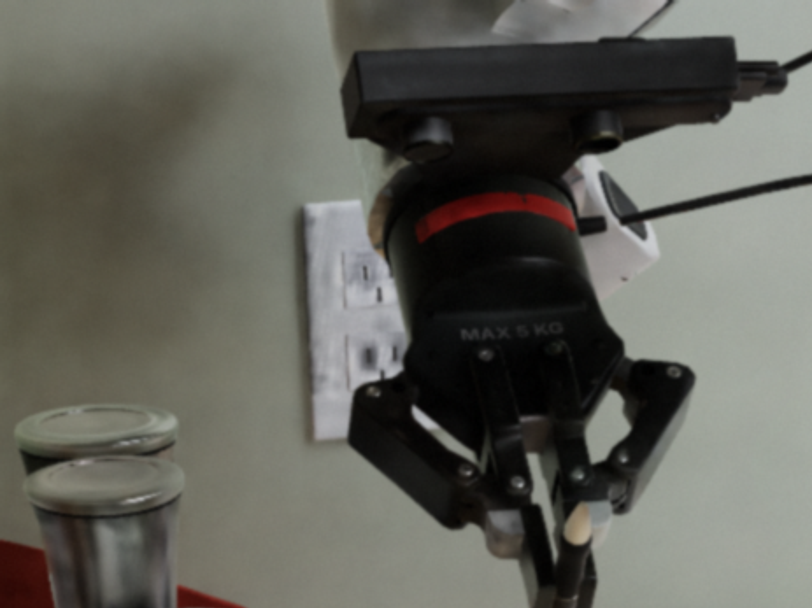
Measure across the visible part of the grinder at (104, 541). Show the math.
Actual span ≈ 5.2 cm
Opposite edges: (49, 556), (178, 523)
Span in the image = √((178 − 49)² + (556 − 523)²) = 133 px
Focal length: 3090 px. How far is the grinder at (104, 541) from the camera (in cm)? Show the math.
Distance from the camera = focal length × actual span ÷ span in the image = 3090 × 5.2 ÷ 133 = 120.8 cm
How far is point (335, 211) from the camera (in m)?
1.416
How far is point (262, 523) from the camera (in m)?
1.456
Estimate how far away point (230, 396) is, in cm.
143.4
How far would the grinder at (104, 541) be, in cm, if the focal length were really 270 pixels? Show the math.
Distance from the camera = focal length × actual span ÷ span in the image = 270 × 5.2 ÷ 133 = 10.6 cm
